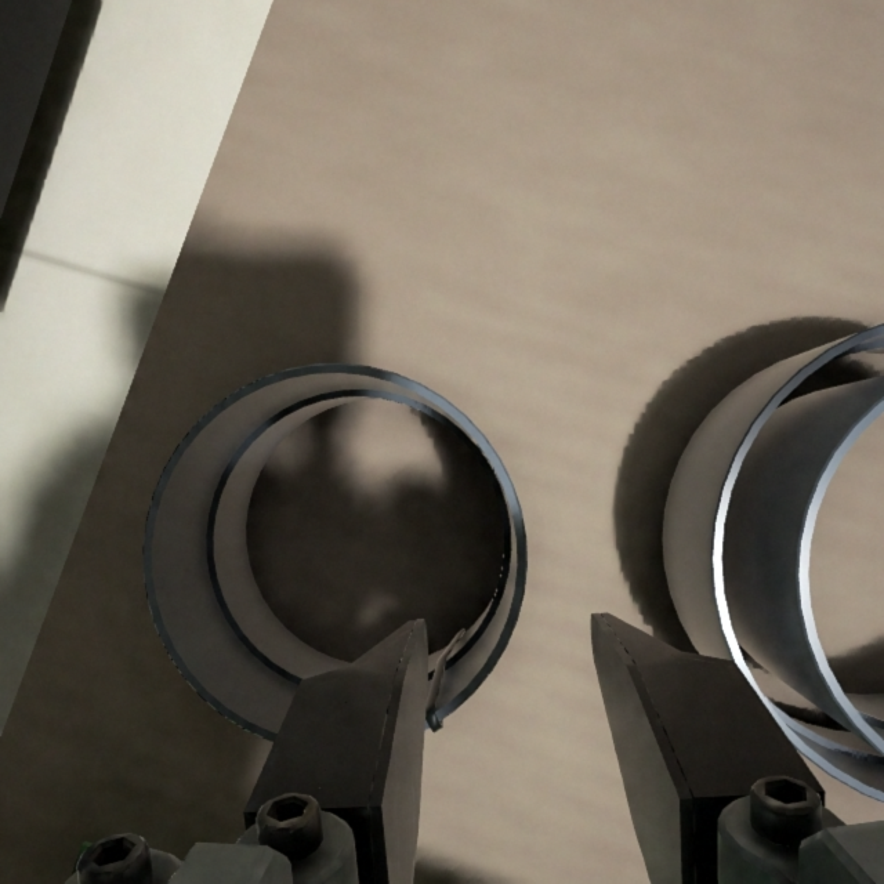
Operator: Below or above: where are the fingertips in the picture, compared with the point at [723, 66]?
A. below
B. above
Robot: A
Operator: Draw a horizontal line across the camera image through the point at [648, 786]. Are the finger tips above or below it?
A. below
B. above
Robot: B
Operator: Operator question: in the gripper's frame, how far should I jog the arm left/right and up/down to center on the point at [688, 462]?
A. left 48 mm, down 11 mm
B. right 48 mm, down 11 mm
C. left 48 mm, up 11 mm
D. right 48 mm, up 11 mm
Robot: D
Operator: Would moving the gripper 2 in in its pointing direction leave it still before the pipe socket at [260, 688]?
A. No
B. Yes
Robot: A
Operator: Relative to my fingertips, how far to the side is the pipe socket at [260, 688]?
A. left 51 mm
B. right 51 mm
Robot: A
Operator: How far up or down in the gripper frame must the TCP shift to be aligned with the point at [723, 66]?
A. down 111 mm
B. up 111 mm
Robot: B
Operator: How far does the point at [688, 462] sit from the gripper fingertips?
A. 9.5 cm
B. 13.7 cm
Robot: A
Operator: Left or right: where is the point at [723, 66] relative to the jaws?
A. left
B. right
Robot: B
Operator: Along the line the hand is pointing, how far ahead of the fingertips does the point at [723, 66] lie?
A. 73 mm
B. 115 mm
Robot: B
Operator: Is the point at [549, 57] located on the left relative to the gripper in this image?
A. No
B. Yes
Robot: A
